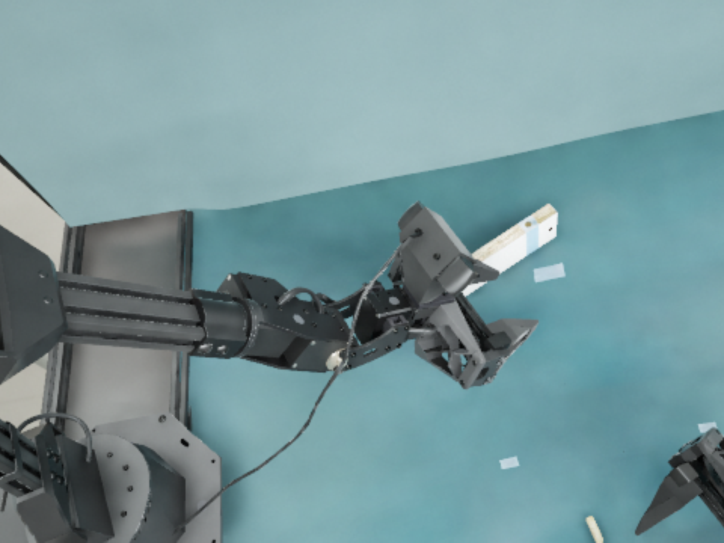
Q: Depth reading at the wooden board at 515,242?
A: 767 millimetres
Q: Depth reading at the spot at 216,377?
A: 820 millimetres
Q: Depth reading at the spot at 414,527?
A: 697 millimetres
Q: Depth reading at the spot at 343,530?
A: 711 millimetres
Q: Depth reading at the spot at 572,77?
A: 794 millimetres
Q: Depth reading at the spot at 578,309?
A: 765 millimetres
